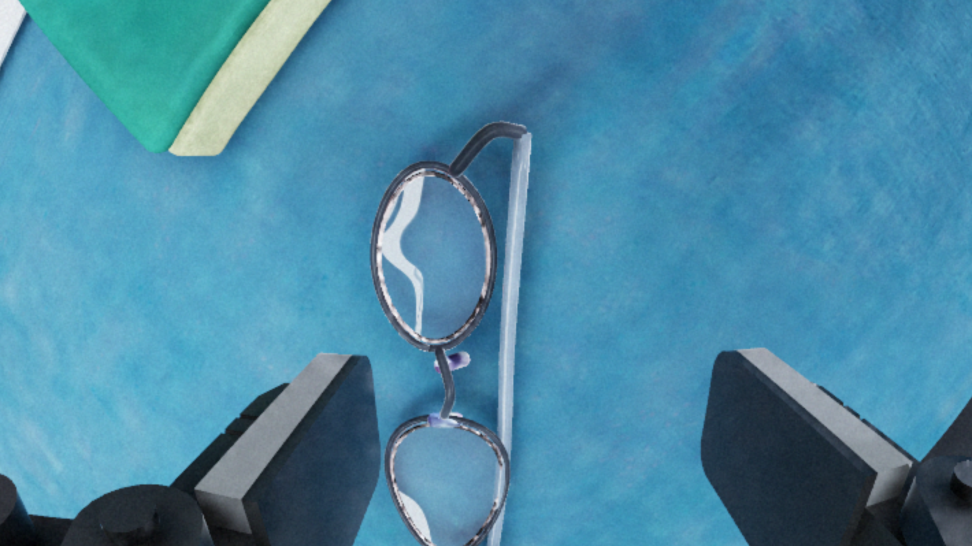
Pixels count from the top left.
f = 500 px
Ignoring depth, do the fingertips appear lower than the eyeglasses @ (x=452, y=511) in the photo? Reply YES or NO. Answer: NO.
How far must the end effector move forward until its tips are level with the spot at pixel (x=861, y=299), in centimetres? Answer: Approximately 6.6 cm.
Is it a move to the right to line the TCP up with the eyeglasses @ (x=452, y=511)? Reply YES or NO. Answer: NO.
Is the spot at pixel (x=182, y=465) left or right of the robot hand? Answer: Left.
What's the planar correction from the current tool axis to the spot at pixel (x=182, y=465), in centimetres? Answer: It's 12.1 cm to the left and 6.5 cm down.
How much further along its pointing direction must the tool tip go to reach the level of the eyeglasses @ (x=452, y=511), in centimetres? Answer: About 5.8 cm along the axis.
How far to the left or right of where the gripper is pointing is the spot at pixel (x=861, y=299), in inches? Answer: Maybe 4.4 in to the right.
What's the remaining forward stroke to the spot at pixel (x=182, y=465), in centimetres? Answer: Close to 6.3 cm.
